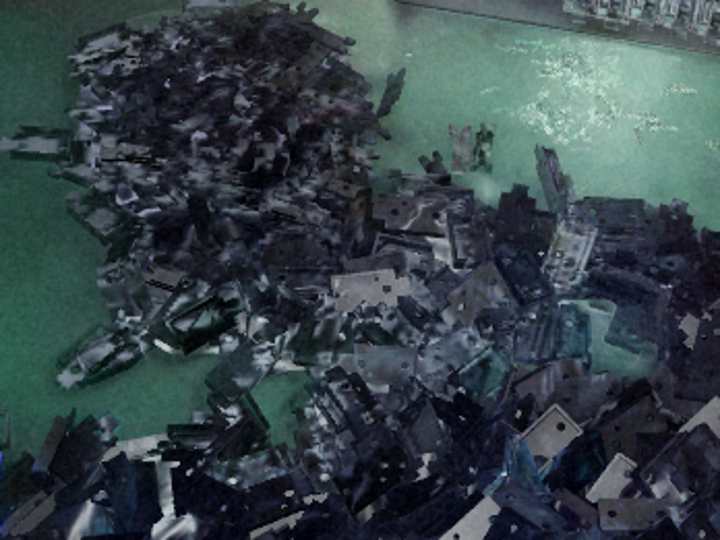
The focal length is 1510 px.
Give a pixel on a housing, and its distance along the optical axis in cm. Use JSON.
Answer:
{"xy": [549, 172], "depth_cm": 78.1}

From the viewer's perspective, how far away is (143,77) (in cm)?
81.1

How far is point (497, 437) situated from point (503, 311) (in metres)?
0.07

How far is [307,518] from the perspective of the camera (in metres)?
0.66

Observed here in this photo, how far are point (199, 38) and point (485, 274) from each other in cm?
21.8

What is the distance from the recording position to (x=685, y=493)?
2.207ft

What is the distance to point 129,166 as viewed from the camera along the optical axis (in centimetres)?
78.6

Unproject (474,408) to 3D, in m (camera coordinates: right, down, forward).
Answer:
(0.054, 0.065, 0.709)

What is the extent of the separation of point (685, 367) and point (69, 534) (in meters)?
0.30

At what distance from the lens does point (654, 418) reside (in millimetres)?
695

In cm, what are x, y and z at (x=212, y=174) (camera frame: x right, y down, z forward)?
(-7.6, -4.9, 77.4)

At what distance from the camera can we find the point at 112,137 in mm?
791

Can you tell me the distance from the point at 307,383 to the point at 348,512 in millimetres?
72

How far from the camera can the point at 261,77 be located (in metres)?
0.81

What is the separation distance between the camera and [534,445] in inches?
27.47
